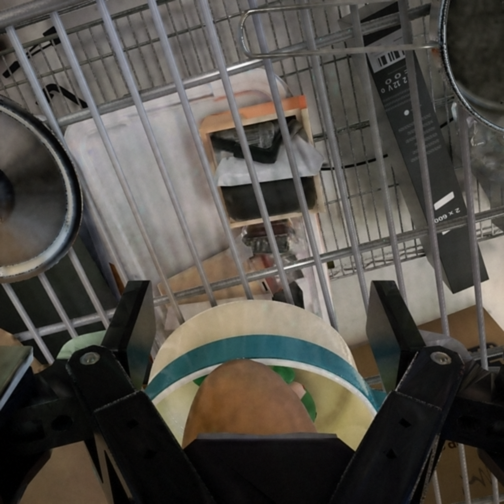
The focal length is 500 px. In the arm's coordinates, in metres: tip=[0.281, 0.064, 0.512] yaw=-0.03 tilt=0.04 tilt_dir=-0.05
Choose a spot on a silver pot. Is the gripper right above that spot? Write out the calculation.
Silver pot: pixel (463, 47)
Where the gripper would land: (239, 80)
Error right in the picture ≈ 0.090 m
Error up in the picture ≈ 0.075 m
Picture right, in the arm's axes = (cos(yaw), sin(yaw)) = (cos(-0.03), sin(-0.03)) = (1.000, -0.030)
Picture up, in the arm's axes = (-sin(yaw), cos(yaw)) = (0.030, 1.000)
Move = error right · picture right + error up · picture up = 0.090 · (1.000, -0.030) + 0.075 · (0.030, 1.000) = (0.092, 0.072) m
Goal = tip + move = (0.281, 0.064) + (0.092, 0.072) = (0.373, 0.136) m
Distance to move = √(0.092² + 0.072²) = 0.117 m
Lined up (within 0.02 m)? 0.117 ≥ 0.02, so no
